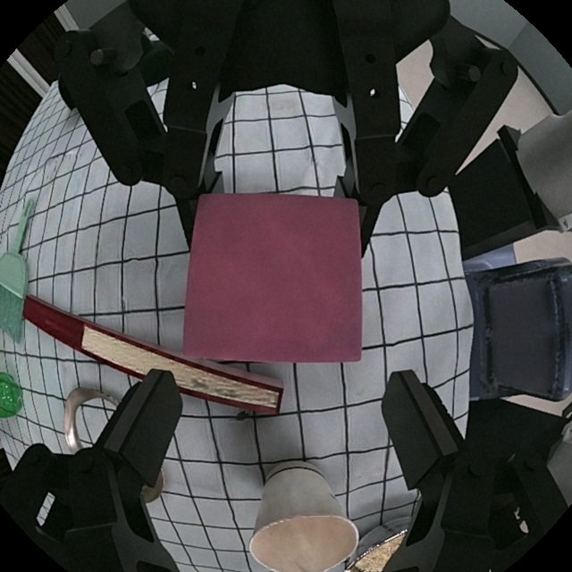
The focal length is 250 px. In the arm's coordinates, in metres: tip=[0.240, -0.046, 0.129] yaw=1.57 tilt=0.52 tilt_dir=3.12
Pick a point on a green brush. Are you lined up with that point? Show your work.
Green brush: pixel (17, 289)
Spot straight below the gripper: (281, 350)
Gap right in the picture ~ -0.344 m
Gap up in the picture ~ 0.044 m
Picture right, in the arm's axes = (cos(yaw), sin(yaw)) = (cos(1.57), sin(1.57)) = (0.001, 1.000)
Picture up, in the arm's axes = (-sin(yaw), cos(yaw)) = (-1.000, 0.001)
Move = gap right * picture right + gap up * picture up = -0.344 * (0.001, 1.000) + 0.044 * (-1.000, 0.001) = (-0.044, -0.344) m
New position = tip + move = (0.240, -0.046) + (-0.044, -0.344) = (0.196, -0.390) m
Distance to move = sqrt((-0.044)**2 + (-0.344)**2) = 0.347 m
Lined up (within 0.02 m)? 0.347 >= 0.02, so no
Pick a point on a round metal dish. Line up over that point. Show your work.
Round metal dish: pixel (77, 397)
Spot straight below the gripper: (281, 350)
Gap right in the picture ~ -0.214 m
Gap up in the picture ~ -0.068 m
Picture right, in the arm's axes = (cos(yaw), sin(yaw)) = (cos(1.57), sin(1.57)) = (0.001, 1.000)
Picture up, in the arm's axes = (-sin(yaw), cos(yaw)) = (-1.000, 0.001)
Move = gap right * picture right + gap up * picture up = -0.214 * (0.001, 1.000) + (-0.068) * (-1.000, 0.001) = (0.068, -0.214) m
New position = tip + move = (0.240, -0.046) + (0.068, -0.214) = (0.308, -0.260) m
Distance to move = sqrt(0.068**2 + (-0.214)**2) = 0.225 m
Lined up already (within 0.02 m)? 0.225 >= 0.02, so no
